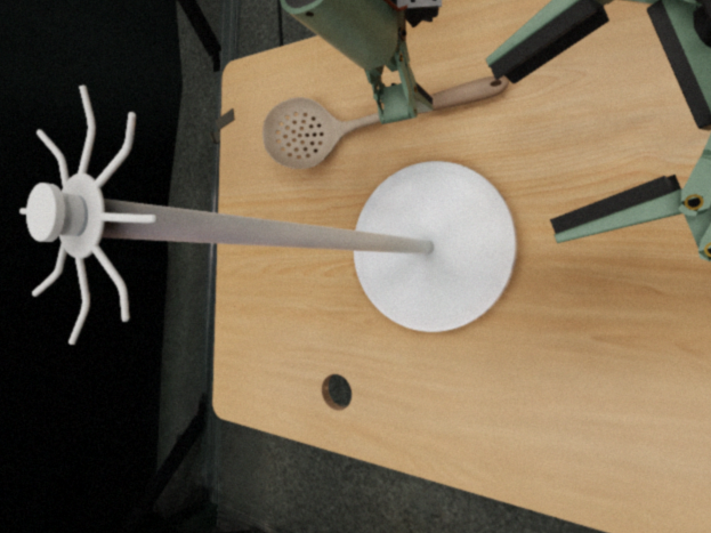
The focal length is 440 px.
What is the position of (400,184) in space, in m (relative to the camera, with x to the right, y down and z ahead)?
(0.056, -0.105, 0.561)

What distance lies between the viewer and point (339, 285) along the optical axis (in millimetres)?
618

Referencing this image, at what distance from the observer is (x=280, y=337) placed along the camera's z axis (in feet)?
2.205

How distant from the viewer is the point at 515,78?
23.3cm

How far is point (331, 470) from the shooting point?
53.22 inches

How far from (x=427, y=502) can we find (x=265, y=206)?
37.44 inches

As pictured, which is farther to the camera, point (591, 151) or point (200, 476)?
point (200, 476)

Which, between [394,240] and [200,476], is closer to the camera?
[394,240]

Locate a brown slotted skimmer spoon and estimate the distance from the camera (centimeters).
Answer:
[333, 128], 61.6 centimeters

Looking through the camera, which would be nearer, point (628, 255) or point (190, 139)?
point (628, 255)

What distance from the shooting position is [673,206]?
0.179 m

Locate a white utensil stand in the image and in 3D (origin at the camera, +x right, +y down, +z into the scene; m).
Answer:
[420,244], at (0.074, -0.025, 0.502)

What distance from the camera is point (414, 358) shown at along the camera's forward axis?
55.9 cm

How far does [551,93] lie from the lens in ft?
1.575

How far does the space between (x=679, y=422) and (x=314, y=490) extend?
1.194 meters

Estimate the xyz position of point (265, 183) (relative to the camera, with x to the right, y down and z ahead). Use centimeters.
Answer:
(-14.2, -13.1, 69.0)

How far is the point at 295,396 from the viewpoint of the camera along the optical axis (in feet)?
2.154

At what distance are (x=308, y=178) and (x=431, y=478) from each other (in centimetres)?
43.7

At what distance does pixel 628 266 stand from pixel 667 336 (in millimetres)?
74
